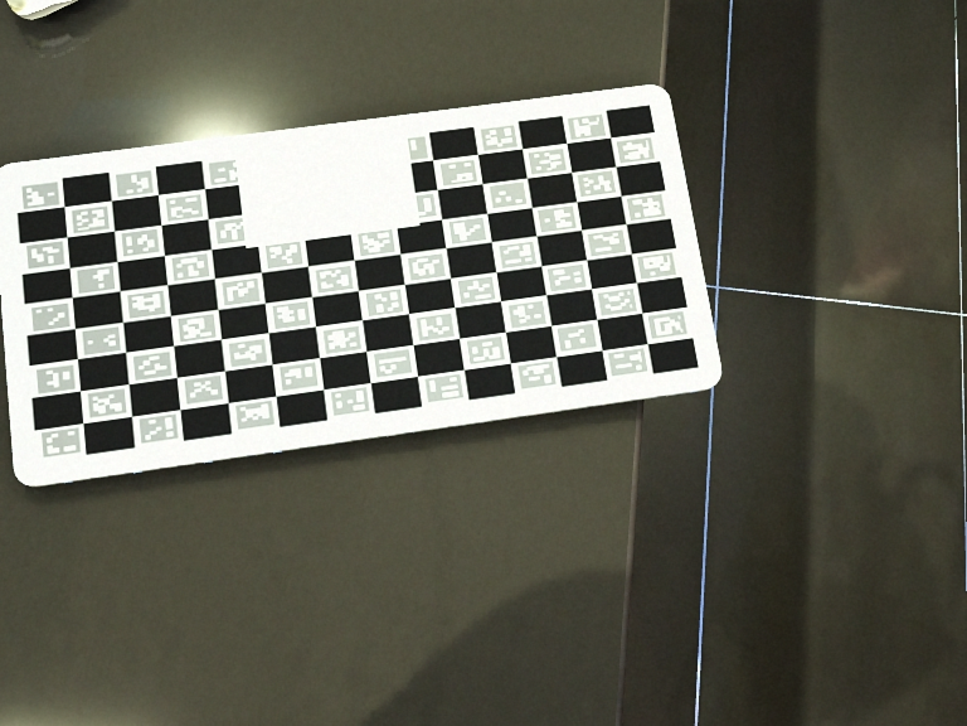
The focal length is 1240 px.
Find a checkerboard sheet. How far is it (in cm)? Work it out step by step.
Pixel: (605, 295)
Endpoints: (325, 125), (370, 438)
Span in pixels = sqrt((370 - 325)^2 + (438 - 125)^2) = 316 px
True span: about 12.8 cm
Depth = focal length * true span / span in pixels = 1240 * 12.8 / 316 = 50.2 cm
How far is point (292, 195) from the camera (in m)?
0.492
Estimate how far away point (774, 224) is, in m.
1.530
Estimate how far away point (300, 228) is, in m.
0.489
